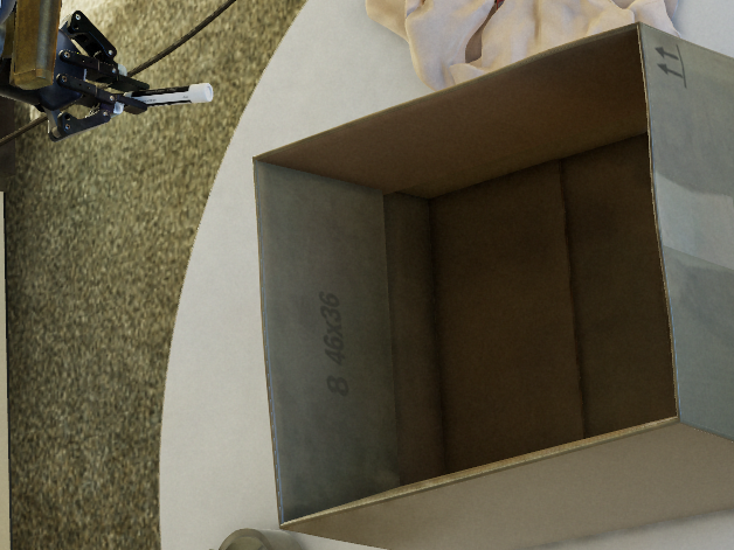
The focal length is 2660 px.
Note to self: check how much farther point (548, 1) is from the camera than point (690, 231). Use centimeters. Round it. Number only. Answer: 39
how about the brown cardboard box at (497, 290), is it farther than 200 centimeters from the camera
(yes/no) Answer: Yes
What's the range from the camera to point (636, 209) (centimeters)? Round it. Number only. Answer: 256
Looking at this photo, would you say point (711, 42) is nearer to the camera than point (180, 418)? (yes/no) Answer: Yes
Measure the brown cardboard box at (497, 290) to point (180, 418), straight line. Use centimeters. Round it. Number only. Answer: 47
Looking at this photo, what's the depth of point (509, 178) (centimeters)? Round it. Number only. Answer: 266
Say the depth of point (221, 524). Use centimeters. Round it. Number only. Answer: 288
